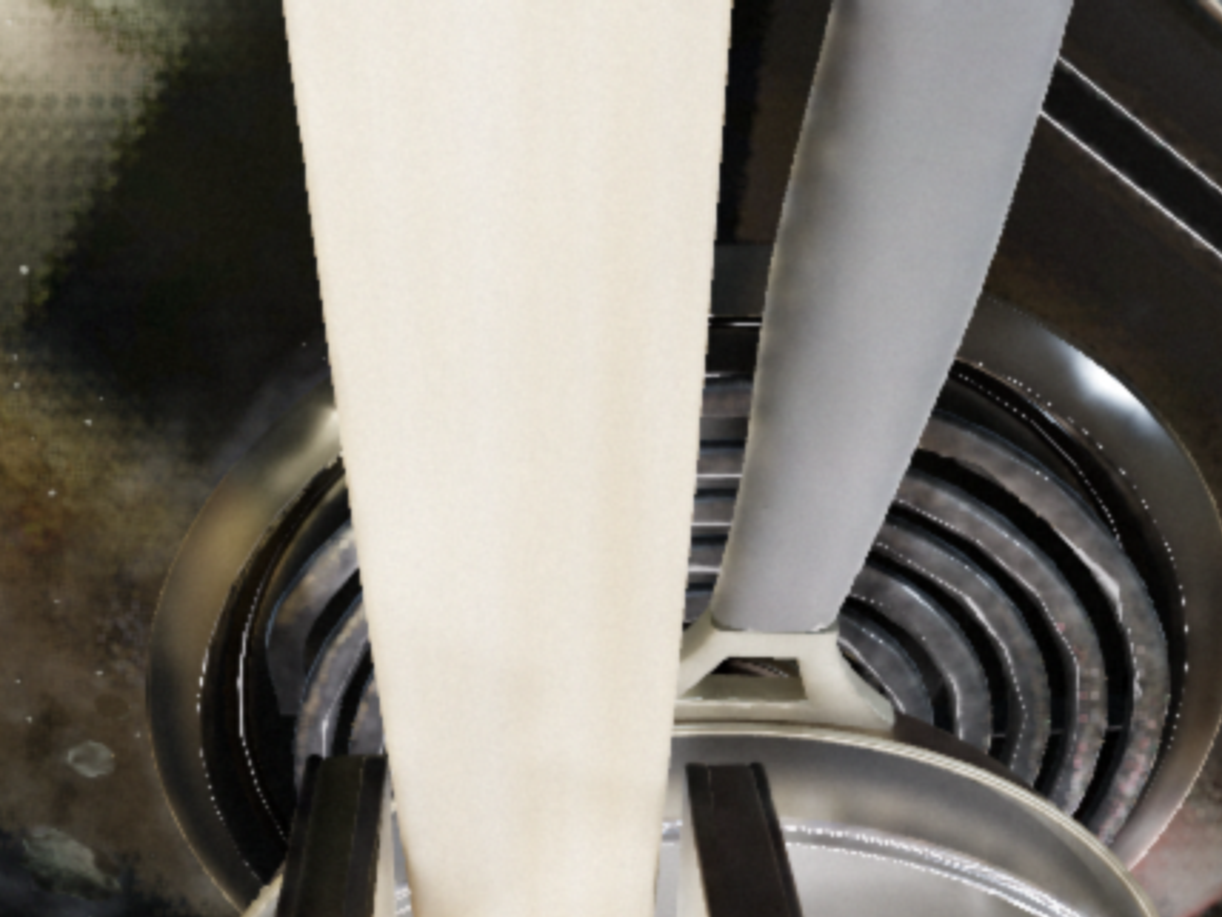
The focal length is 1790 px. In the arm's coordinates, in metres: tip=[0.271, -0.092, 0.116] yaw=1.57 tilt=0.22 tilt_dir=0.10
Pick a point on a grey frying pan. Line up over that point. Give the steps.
Grey frying pan: pixel (820, 438)
Going straight down, the gripper lands at: (493, 59)
Gap right in the picture ~ 0.044 m
Gap up in the picture ~ -0.022 m
Picture right, in the arm's axes = (cos(yaw), sin(yaw)) = (cos(1.57), sin(1.57)) = (0.001, 1.000)
Picture up, in the arm's axes = (-sin(yaw), cos(yaw)) = (-1.000, 0.001)
Move = gap right * picture right + gap up * picture up = 0.044 * (0.001, 1.000) + (-0.022) * (-1.000, 0.001) = (0.022, 0.044) m
Target = tip + move = (0.271, -0.092) + (0.022, 0.044) = (0.293, -0.048) m
Distance to move = sqrt(0.022**2 + 0.044**2) = 0.049 m
Lined up before the move (within 0.02 m)? 0.049 >= 0.02, so no
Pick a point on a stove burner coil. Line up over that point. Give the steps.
Stove burner coil: pixel (915, 547)
Going straight down, the gripper lands at: (493, 59)
Gap right in the picture ~ 0.081 m
Gap up in the picture ~ -0.094 m
Picture right, in the arm's axes = (cos(yaw), sin(yaw)) = (cos(1.57), sin(1.57)) = (0.001, 1.000)
Picture up, in the arm's axes = (-sin(yaw), cos(yaw)) = (-1.000, 0.001)
Move = gap right * picture right + gap up * picture up = 0.081 * (0.001, 1.000) + (-0.094) * (-1.000, 0.001) = (0.094, 0.081) m
Target = tip + move = (0.271, -0.092) + (0.094, 0.081) = (0.365, -0.011) m
Distance to move = sqrt(0.094**2 + 0.081**2) = 0.124 m
Lined up before the move (within 0.02 m)? 0.124 >= 0.02, so no
